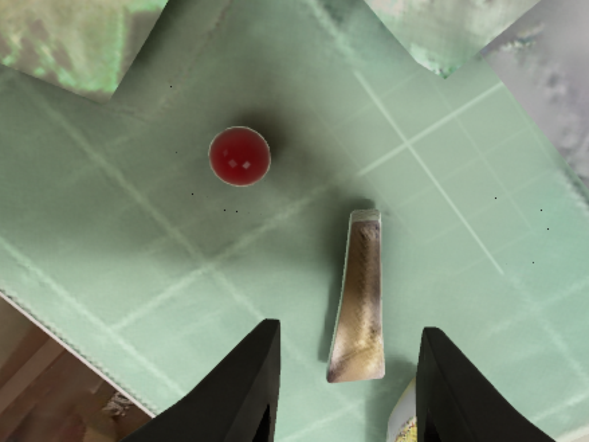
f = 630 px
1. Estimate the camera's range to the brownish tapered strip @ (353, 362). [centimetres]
Roughly 13.5 cm.
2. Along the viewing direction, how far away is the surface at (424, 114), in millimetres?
Roughly 111 mm.
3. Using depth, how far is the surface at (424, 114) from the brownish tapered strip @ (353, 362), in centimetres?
Roughly 5.6 cm.
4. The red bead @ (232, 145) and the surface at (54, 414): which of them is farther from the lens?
The surface at (54, 414).
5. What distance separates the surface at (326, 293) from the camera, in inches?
Roughly 5.3 in.
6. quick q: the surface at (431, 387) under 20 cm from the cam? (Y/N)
Y.
